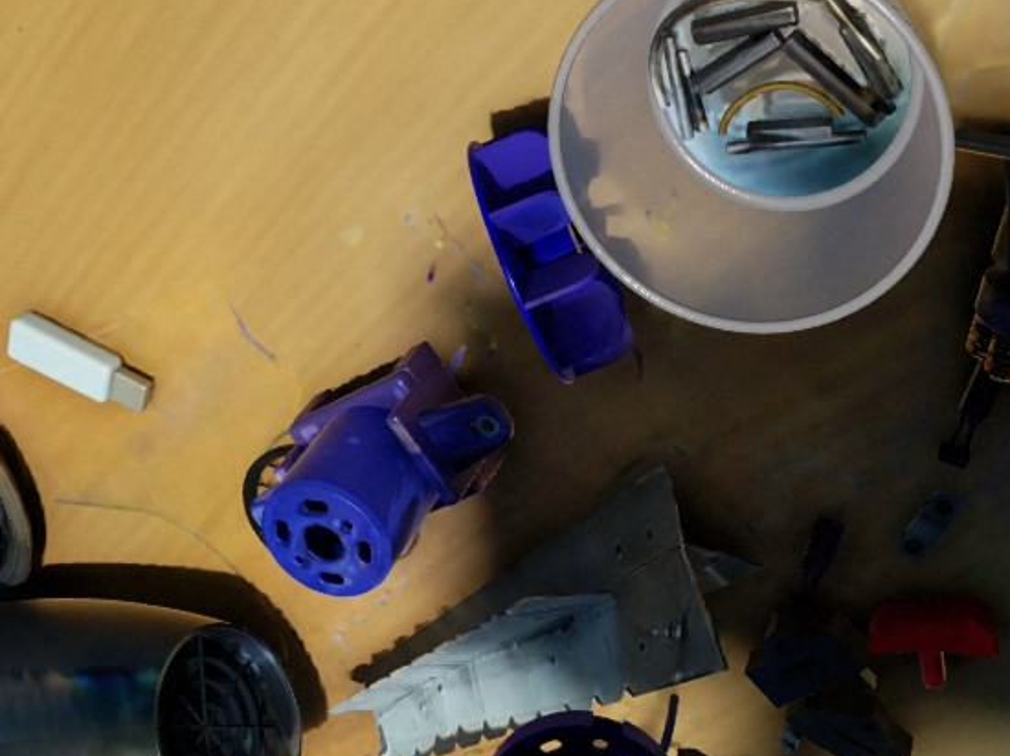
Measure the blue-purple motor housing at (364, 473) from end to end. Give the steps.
Physical span ≈ 5.3 cm
Opposite edges: (273, 557), (458, 388)
Span in the image = √((458 - 273)² + (557 - 388)²) = 251 px
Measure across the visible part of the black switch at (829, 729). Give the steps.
Physical span ≈ 2.9 cm
Opposite edges: (784, 718), (911, 750)
Span in the image = √((911 - 784)² + (750 - 718)²) = 131 px
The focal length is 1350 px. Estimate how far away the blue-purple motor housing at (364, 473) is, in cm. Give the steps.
Depth = focal length × physical span / span in the image = 1350 × 5.3 / 251 = 28.5 cm
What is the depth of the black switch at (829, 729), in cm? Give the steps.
Depth = focal length × physical span / span in the image = 1350 × 2.9 / 131 = 29.9 cm
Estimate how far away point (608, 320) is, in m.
0.239
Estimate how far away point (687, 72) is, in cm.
24.2
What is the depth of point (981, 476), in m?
0.273
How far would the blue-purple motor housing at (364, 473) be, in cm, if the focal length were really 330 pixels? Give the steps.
Depth = focal length × physical span / span in the image = 330 × 5.3 / 251 = 7.0 cm
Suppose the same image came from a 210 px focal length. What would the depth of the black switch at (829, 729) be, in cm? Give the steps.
Depth = focal length × physical span / span in the image = 210 × 2.9 / 131 = 4.6 cm
